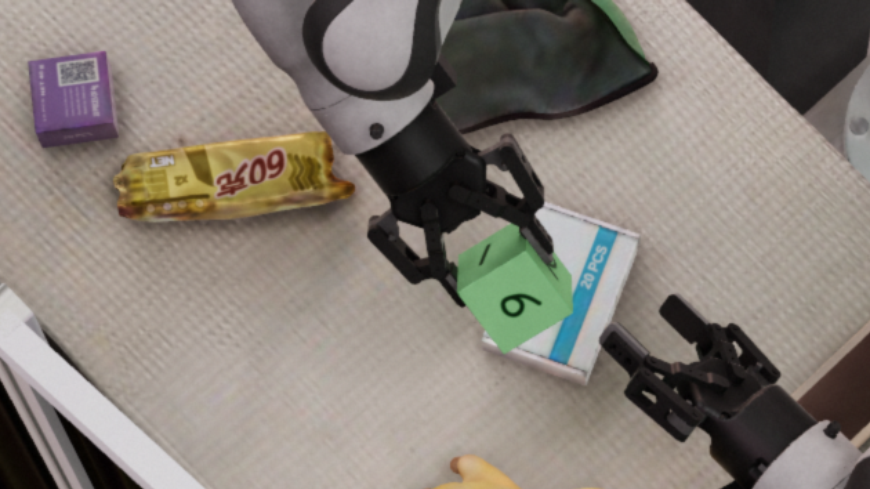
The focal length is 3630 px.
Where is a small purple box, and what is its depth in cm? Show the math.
Position in the image: (83, 109)
Opposite edges: (67, 56), (79, 143)
Span in pixels = sqrt((79 - 67)^2 + (143 - 56)^2) = 88 px
Actual span: about 7.3 cm
Depth = focal length * actual span / span in pixels = 3630 * 7.3 / 88 = 301.1 cm
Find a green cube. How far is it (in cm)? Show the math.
Position in the image: (517, 311)
Opposite edges: (486, 237), (543, 331)
Span in pixels = sqrt((543 - 486)^2 + (331 - 237)^2) = 110 px
Actual span: about 9.1 cm
Depth = focal length * actual span / span in pixels = 3630 * 9.1 / 110 = 300.3 cm
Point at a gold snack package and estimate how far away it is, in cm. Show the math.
Position in the image: (156, 185)
Opposite edges: (120, 193), (331, 167)
Span in pixels = sqrt((331 - 120)^2 + (193 - 167)^2) = 213 px
Actual span: about 17.8 cm
Depth = focal length * actual span / span in pixels = 3630 * 17.8 / 213 = 303.4 cm
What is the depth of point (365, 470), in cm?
298.2
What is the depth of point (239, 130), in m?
3.075
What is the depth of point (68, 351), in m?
3.022
